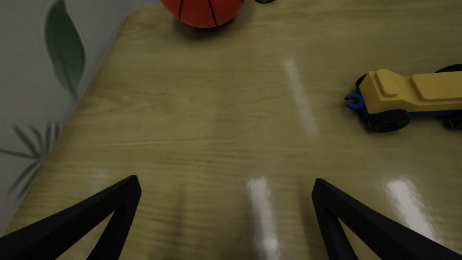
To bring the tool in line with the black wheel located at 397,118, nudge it right.
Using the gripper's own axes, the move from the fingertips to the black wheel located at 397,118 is 13.3 cm to the right, 1.5 cm up and 5.8 cm forward.
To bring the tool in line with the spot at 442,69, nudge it right.
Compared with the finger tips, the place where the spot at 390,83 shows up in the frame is higher.
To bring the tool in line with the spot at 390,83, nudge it right.
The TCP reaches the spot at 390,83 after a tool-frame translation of 12.6 cm to the right, 4.0 cm up and 6.8 cm forward.
